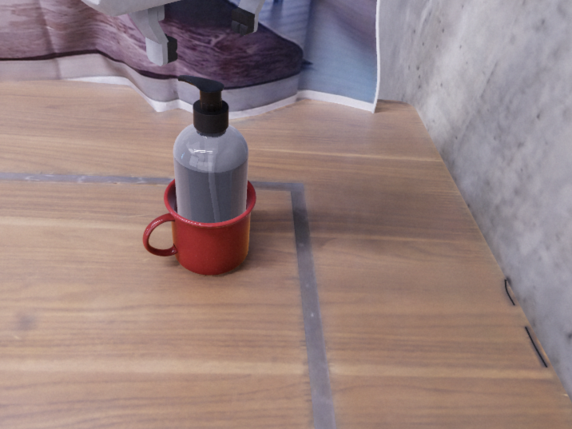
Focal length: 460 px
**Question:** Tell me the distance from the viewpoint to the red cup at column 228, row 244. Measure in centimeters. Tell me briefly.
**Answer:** The depth is 45.5 centimeters.

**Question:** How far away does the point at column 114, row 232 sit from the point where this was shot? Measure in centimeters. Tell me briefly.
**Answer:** 51.4 centimeters.

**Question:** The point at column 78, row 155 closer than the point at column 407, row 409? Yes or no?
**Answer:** No.

